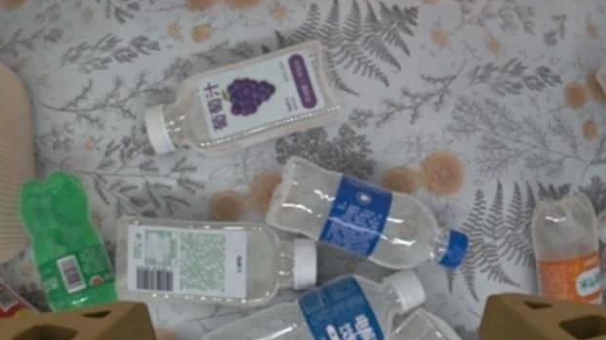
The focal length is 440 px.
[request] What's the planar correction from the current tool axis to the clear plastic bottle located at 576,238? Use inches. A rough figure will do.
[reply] Aligning the claw with the clear plastic bottle located at 576,238 in the end effector's frame takes 8 in to the right and 5 in down.
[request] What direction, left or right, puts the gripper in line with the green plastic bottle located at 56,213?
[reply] It's left for the green plastic bottle located at 56,213.
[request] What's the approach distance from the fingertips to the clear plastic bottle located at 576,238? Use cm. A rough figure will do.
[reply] I'd say 19 cm.
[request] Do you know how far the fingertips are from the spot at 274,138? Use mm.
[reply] That's about 289 mm.
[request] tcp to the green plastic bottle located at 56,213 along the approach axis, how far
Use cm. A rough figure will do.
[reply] Approximately 18 cm.
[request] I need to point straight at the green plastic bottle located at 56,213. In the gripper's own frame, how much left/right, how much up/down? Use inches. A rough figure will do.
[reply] In gripper coordinates, pointing the fingers straight at the green plastic bottle located at 56,213 calls for a shift of 8 in to the left and 3 in down.
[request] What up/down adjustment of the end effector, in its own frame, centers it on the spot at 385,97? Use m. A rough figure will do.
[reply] The up/down offset of the spot at 385,97 from the tool axis, in gripper coordinates, is 0.03 m down.
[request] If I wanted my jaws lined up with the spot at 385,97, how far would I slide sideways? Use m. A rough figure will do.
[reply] From here, 0.06 m to the right.
